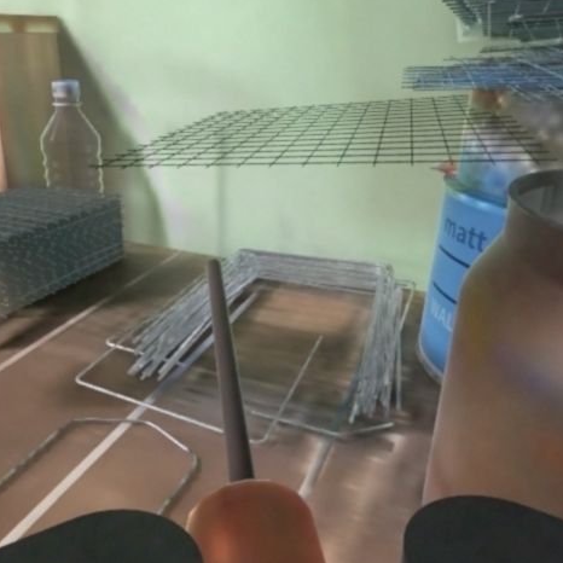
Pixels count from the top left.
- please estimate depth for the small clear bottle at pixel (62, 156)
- about 0.459 metres
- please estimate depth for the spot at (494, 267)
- about 0.182 metres
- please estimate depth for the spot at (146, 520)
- about 0.080 metres
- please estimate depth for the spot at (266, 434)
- about 0.279 metres
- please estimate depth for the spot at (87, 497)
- about 0.233 metres
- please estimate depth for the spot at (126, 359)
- about 0.334 metres
